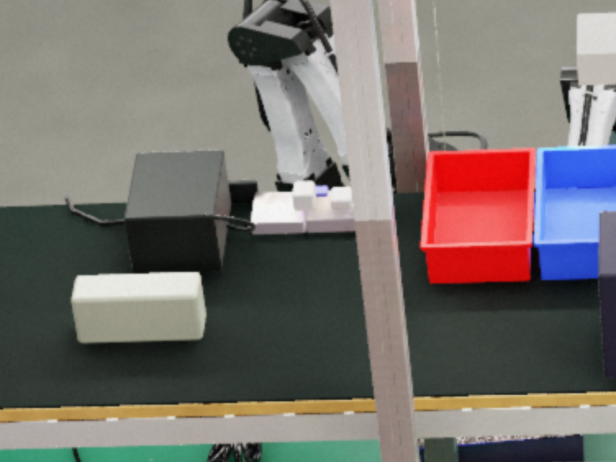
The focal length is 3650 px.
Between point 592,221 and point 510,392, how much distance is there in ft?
1.057

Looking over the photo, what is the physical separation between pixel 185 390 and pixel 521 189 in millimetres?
520

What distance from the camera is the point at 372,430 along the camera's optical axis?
4165 mm

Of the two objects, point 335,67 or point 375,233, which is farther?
point 335,67

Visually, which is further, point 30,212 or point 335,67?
point 335,67

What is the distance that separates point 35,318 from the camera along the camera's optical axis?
4.314 metres

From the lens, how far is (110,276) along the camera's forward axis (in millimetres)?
4253

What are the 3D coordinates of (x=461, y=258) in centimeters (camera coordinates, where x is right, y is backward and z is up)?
(17.9, -426.4, -3.2)

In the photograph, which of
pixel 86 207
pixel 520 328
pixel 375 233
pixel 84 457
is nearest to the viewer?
pixel 375 233

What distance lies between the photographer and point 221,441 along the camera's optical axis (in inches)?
165.03

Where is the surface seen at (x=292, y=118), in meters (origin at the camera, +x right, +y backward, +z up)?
(-0.021, -5.038, 0.155)

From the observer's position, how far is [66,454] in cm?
491.2

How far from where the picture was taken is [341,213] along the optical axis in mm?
4382

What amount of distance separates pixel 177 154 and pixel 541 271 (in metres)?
0.472

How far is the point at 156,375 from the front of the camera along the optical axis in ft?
13.799

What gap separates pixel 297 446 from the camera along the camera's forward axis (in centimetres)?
487.8

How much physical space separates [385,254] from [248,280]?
40.7 centimetres
